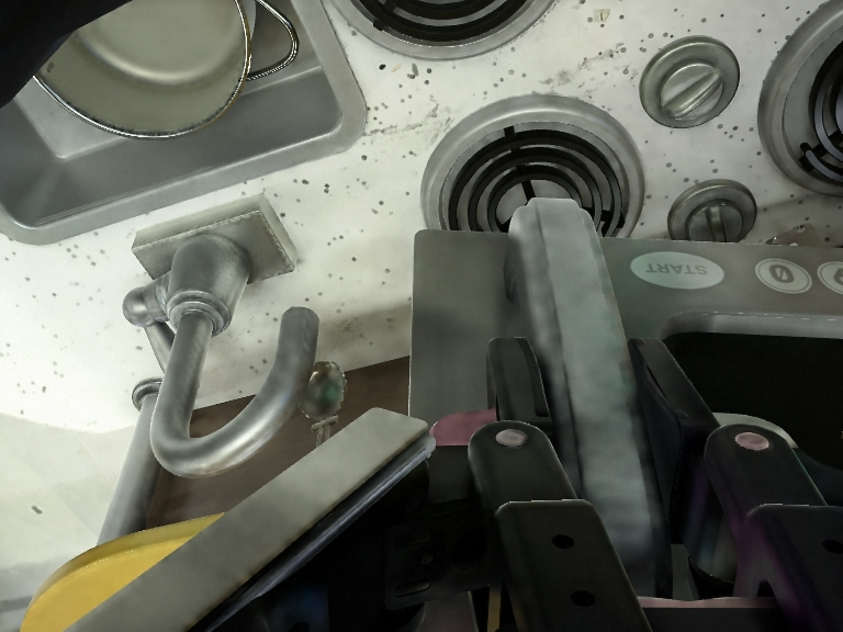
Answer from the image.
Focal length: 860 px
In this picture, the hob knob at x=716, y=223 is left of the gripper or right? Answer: Right.
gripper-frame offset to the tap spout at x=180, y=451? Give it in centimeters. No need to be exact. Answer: Left 14 cm / down 13 cm / forward 20 cm.
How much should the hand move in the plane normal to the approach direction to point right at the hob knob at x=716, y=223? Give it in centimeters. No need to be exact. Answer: Right 15 cm / down 7 cm.
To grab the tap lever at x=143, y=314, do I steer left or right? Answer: Left.
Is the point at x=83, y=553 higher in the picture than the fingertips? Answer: No.
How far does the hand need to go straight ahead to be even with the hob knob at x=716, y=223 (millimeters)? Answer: 342 mm.
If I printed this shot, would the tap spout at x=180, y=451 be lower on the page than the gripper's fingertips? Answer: Yes.
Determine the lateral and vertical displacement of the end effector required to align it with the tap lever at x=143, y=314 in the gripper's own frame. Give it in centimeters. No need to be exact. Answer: Left 20 cm / down 12 cm.
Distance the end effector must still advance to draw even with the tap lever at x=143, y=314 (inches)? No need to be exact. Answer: 13 in.
